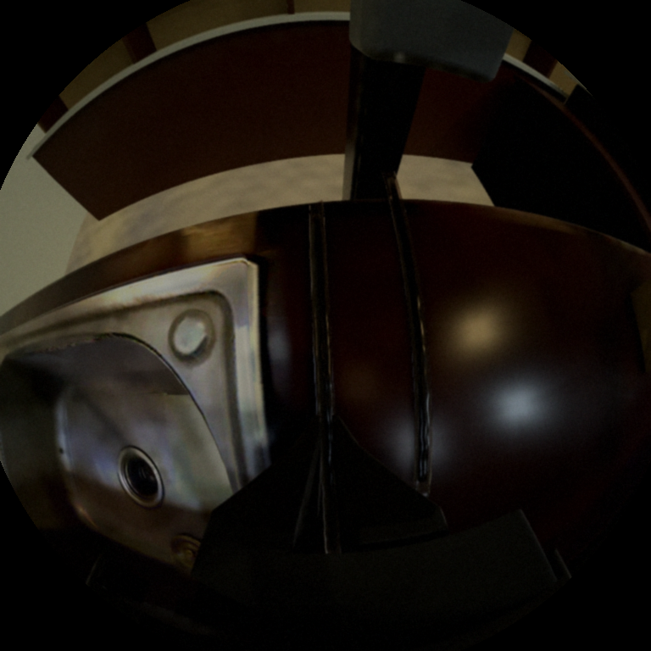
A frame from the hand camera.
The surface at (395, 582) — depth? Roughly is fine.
It's about 1 inch away.
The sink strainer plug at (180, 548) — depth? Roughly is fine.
It's about 9 inches away.
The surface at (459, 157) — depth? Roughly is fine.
It's about 47 inches away.
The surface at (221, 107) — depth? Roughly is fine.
It's about 30 inches away.
